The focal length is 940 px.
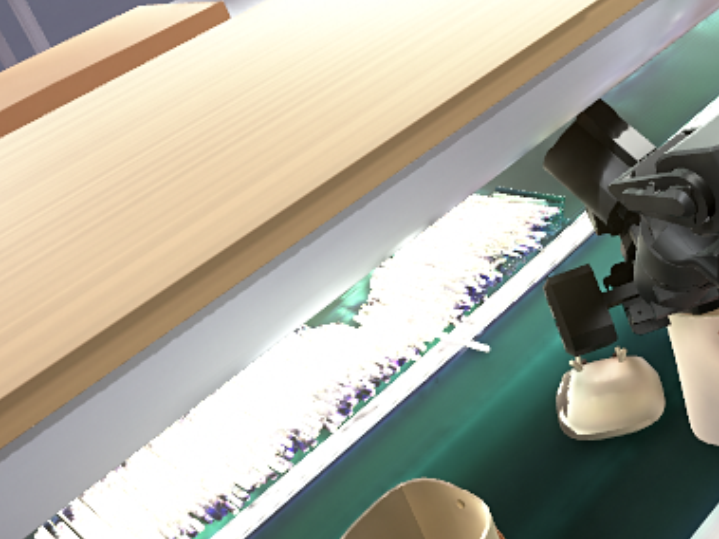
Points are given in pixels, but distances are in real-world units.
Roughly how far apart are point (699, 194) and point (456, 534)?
0.344 metres

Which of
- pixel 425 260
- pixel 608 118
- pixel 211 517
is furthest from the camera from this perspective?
pixel 425 260

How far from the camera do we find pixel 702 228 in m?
0.543

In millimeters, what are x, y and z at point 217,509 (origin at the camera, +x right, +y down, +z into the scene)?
(-147, 251, 1004)

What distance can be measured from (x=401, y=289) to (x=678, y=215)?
70.7cm

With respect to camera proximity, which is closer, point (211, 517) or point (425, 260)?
point (211, 517)

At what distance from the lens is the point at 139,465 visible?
1.101 metres

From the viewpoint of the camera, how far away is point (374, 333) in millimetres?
1185

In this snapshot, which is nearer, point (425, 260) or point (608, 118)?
point (608, 118)

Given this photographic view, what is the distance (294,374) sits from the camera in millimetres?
1146

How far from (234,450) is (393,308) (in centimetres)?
27.8

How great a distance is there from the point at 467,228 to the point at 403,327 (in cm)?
21.6

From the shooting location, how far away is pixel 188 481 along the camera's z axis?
103.9 cm

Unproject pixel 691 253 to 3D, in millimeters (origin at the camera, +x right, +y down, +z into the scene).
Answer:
(206, -10, 572)

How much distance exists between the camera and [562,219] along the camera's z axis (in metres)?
1.258

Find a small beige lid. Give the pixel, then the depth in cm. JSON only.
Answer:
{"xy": [583, 414], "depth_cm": 88.8}

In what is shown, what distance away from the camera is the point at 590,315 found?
0.689 metres

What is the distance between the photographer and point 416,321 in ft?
3.804
